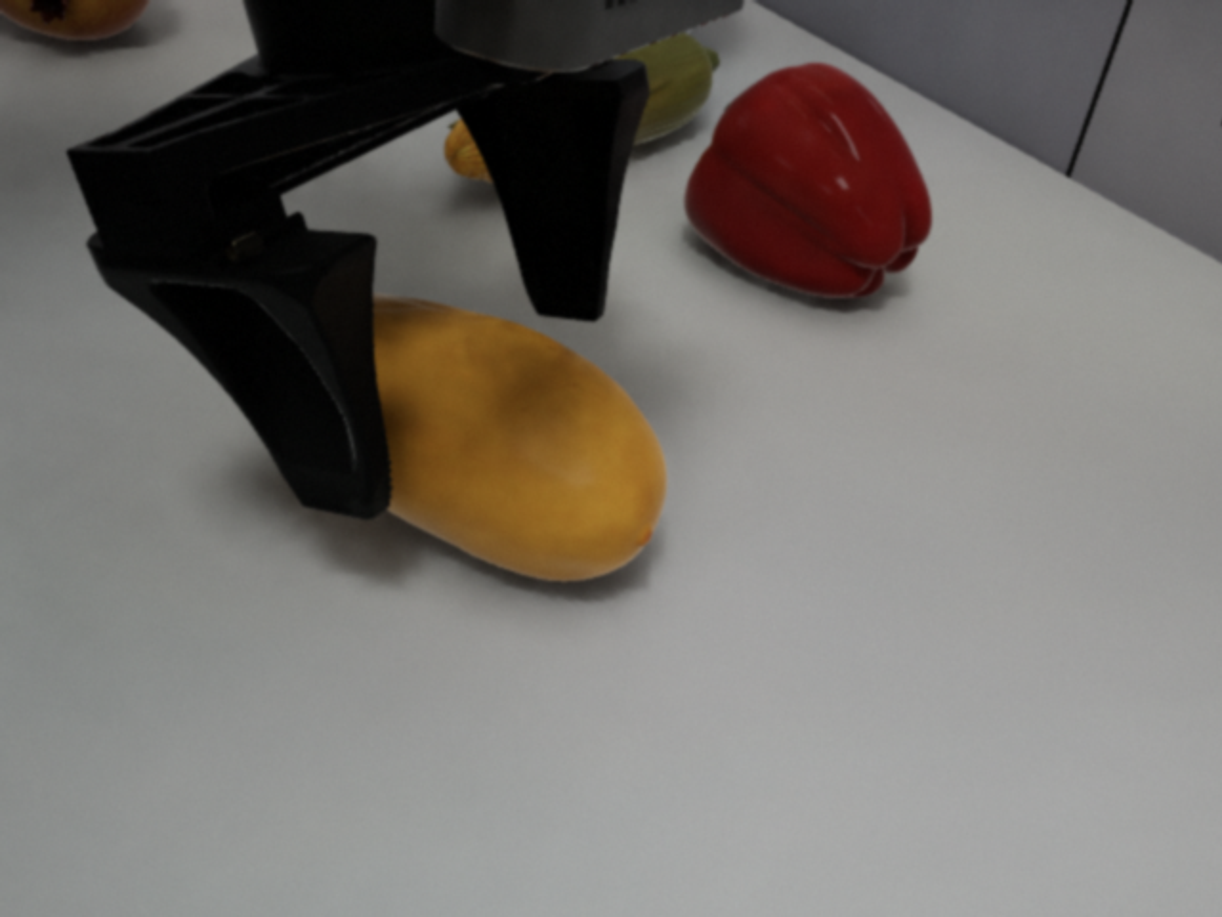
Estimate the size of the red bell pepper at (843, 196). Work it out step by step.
True span ≈ 9.0 cm
Endpoints: (714, 129), (925, 239)
Span in pixels = √((925 − 714)² + (239 − 129)²) = 238 px
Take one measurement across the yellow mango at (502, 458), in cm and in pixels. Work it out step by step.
True span ≈ 6.0 cm
Endpoints: (478, 557), (535, 330)
Span in pixels = √((535 − 478)² + (557 − 330)²) = 234 px
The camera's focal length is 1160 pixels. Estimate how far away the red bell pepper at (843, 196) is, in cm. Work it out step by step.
Depth = focal length × true span ÷ span in pixels = 1160 × 9.0 ÷ 238 = 43.9 cm
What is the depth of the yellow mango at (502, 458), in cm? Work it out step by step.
Depth = focal length × true span ÷ span in pixels = 1160 × 6.0 ÷ 234 = 29.7 cm
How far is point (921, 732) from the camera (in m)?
0.285
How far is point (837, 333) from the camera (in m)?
0.440
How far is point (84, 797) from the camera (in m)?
0.234
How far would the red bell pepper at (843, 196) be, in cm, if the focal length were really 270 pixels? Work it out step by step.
Depth = focal length × true span ÷ span in pixels = 270 × 9.0 ÷ 238 = 10.2 cm
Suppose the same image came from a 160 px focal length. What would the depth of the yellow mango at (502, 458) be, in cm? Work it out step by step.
Depth = focal length × true span ÷ span in pixels = 160 × 6.0 ÷ 234 = 4.1 cm
